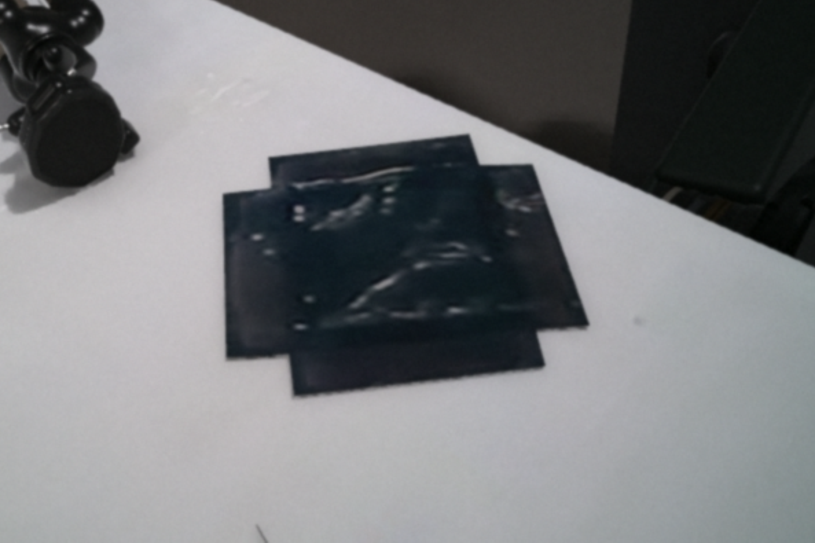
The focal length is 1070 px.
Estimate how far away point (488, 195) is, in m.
0.503
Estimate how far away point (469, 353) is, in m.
0.433
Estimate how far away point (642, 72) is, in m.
1.112
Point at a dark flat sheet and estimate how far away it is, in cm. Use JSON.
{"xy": [319, 241], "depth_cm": 49.0}
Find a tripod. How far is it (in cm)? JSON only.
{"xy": [13, 33], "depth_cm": 53.4}
